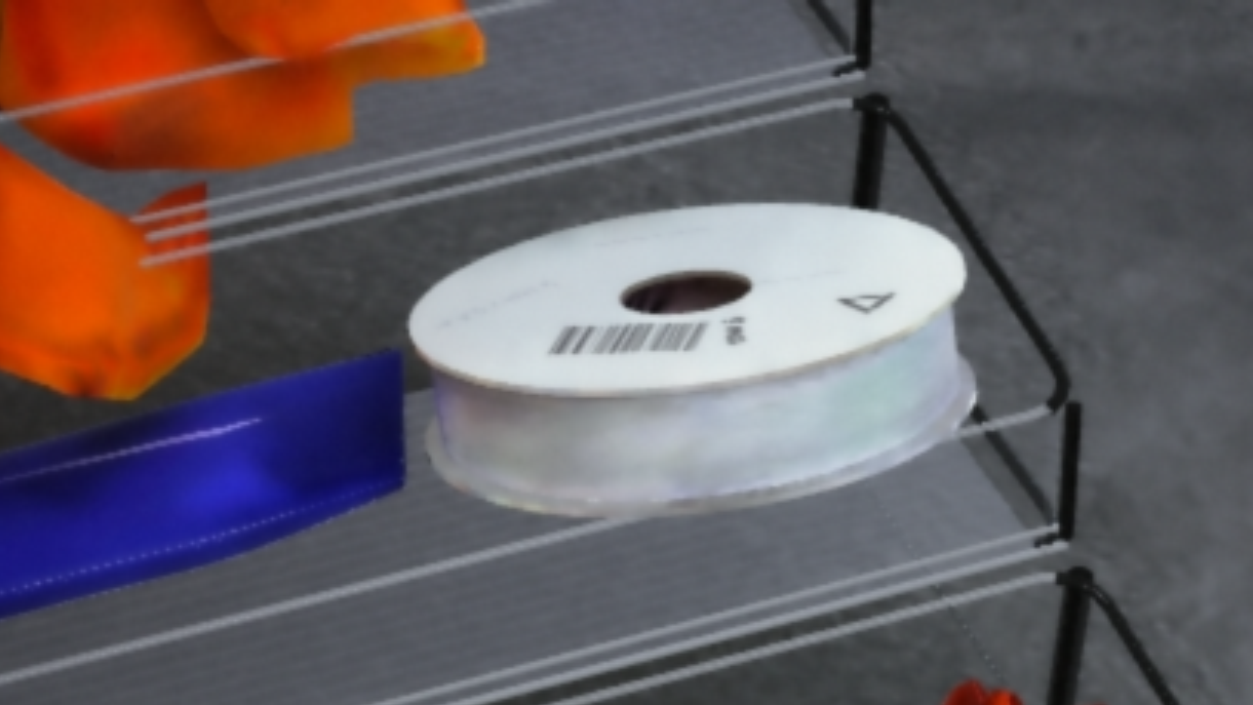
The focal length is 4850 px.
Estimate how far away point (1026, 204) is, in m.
0.857
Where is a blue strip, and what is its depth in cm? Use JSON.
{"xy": [164, 521], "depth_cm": 70.5}
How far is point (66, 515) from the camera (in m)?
0.704
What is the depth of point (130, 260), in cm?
70.8
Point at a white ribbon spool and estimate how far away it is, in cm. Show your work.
Pixel: (758, 410)
Edges: (434, 397), (954, 324)
Size in pixels = sqrt((954 - 434)^2 + (397 - 324)^2) = 525 px
Actual size: about 7.6 cm
Depth = focal length * actual size / size in pixels = 4850 * 7.6 / 525 = 70.2 cm
